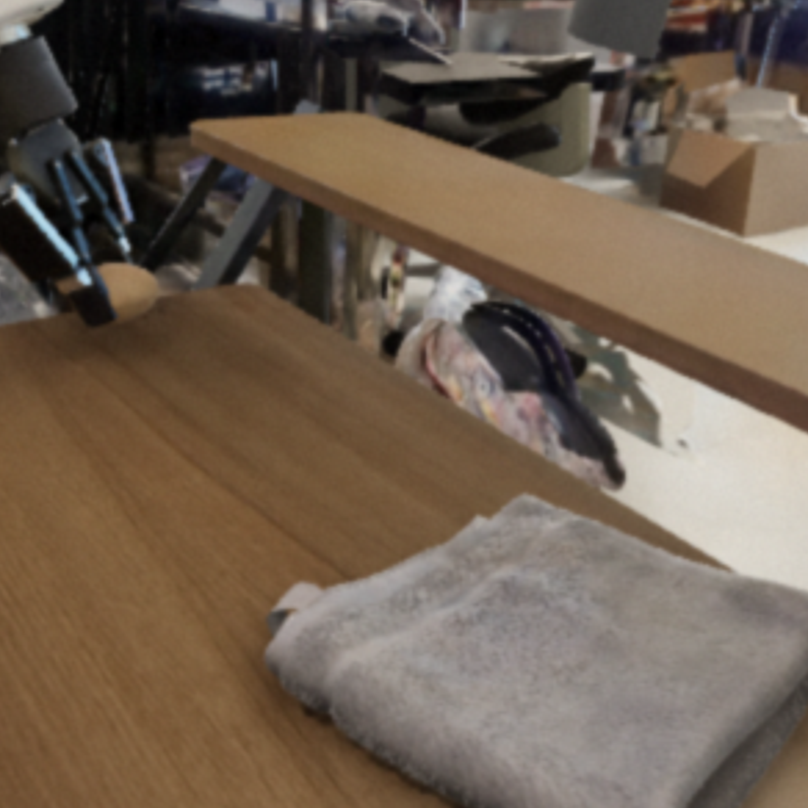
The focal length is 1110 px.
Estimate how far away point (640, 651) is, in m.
0.435
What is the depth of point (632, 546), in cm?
50.8
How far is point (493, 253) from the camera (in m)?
0.557
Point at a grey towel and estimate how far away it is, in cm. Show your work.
Location: (612, 654)
Edges: (396, 565), (768, 772)
Size in pixels = √((768 - 396)² + (772 - 565)²) = 426 px
Real size ≈ 17.6 cm
Depth = focal length · real size / size in pixels = 1110 · 17.6 / 426 = 45.9 cm
